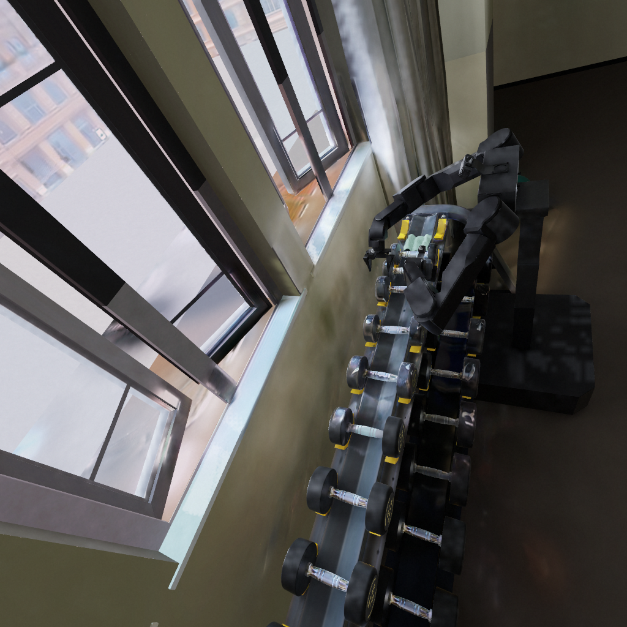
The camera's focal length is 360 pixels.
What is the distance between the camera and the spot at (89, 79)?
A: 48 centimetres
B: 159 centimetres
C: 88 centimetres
C
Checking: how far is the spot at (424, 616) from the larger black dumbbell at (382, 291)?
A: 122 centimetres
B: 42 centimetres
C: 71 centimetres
A
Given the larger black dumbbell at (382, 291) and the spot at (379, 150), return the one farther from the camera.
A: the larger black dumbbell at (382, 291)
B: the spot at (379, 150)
B
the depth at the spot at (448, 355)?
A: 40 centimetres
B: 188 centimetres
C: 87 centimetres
B
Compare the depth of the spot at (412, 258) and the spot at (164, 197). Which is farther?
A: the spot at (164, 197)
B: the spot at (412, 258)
B
